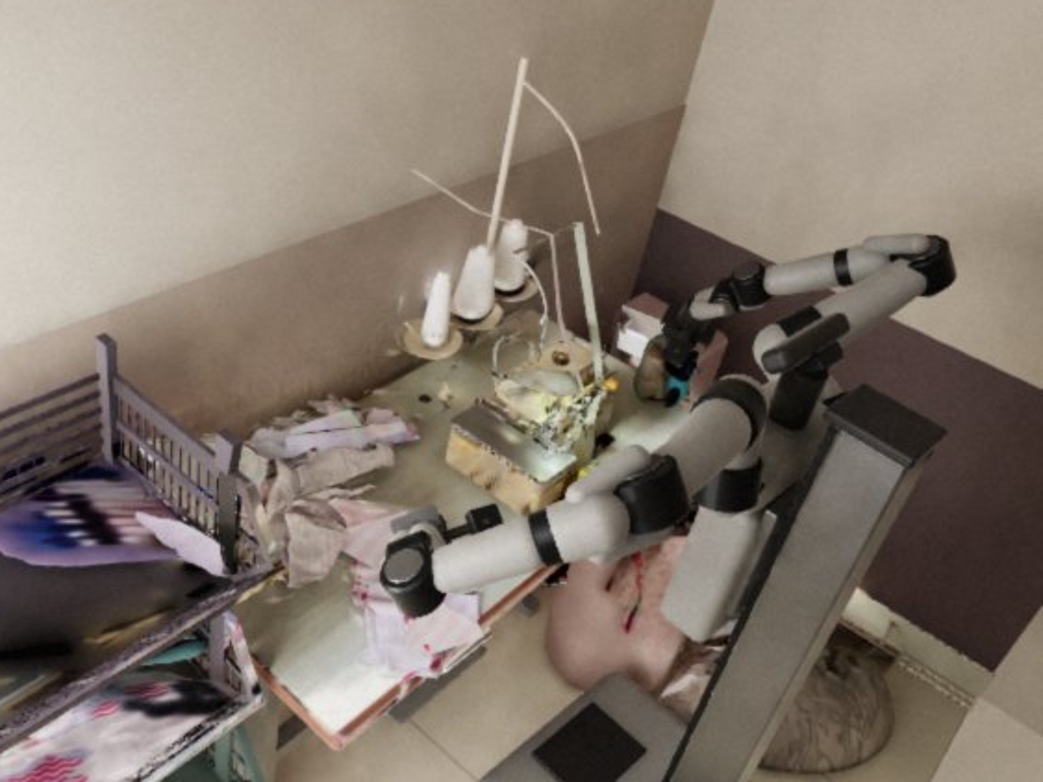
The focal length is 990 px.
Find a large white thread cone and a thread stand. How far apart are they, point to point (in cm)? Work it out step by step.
Large white thread cone: at (475, 299), depth: about 195.6 cm
Thread stand: at (452, 343), depth: about 191.1 cm
Difference across the image: about 9.9 cm
Depth difference = 195.6 - 191.1 = 4.5 cm
Straight-line distance = sqrt(difference across the image^2 + depth difference^2) = sqrt(9.9^2 + 4.5^2) = 10.9 cm
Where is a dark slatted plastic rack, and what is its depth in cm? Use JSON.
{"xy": [26, 642], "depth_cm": 122.9}
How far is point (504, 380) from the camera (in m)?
1.724
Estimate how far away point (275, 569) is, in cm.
125.5
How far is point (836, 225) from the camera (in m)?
2.345
